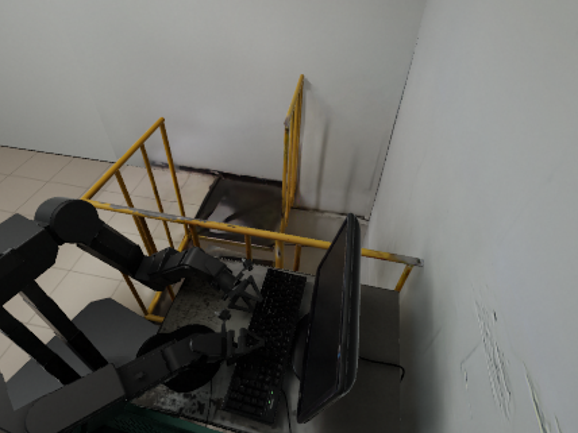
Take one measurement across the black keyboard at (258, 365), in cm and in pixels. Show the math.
Real size ≈ 43.2 cm
Opposite edges: (246, 417), (283, 271)
Apparent size = √((283 - 246)² + (417 - 271)²) = 151 px
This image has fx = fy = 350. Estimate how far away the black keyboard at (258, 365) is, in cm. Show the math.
Depth = focal length × real size / apparent size = 350 × 43.2 / 151 = 100.1 cm
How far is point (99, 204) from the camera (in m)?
1.269
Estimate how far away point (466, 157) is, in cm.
87.7
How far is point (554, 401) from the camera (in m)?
0.442
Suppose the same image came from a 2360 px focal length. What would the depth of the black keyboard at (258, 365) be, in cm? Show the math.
Depth = focal length × real size / apparent size = 2360 × 43.2 / 151 = 675.2 cm
